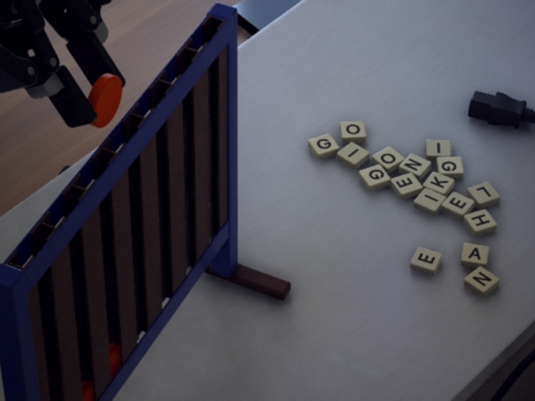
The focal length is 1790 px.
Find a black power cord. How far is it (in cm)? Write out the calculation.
Position in the image: (495, 112)
Endpoints: (518, 128), (524, 100)
Apparent size = √((524 - 518)² + (128 - 100)²) = 29 px
Physical size ≈ 2.3 cm
Depth = focal length · physical size / apparent size = 1790 · 2.3 / 29 = 142.0 cm
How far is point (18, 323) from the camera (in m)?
0.99
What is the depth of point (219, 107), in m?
1.17
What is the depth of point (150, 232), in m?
1.13
